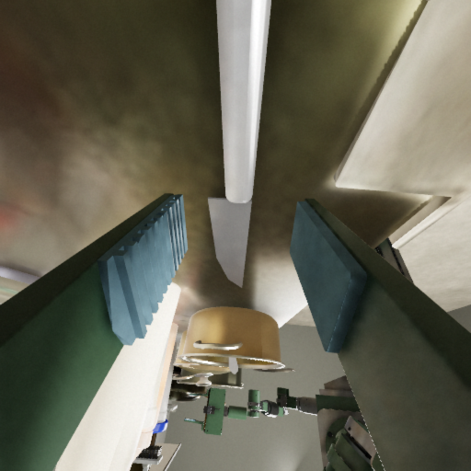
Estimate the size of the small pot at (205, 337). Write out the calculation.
Physical span ≈ 17.6 cm
Edge pixels: (186, 333), (279, 340)
Apparent span = √((279 - 186)² + (340 - 333)²) = 93 px
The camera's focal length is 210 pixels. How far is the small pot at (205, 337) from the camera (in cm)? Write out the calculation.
Distance from the camera = focal length · physical span / apparent span = 210 · 17.6 / 93 = 39.7 cm
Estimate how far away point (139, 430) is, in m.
0.228
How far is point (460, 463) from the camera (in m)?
0.022
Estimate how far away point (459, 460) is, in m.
0.022
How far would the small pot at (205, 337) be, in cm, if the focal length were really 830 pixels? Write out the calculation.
Distance from the camera = focal length · physical span / apparent span = 830 · 17.6 / 93 = 157.1 cm
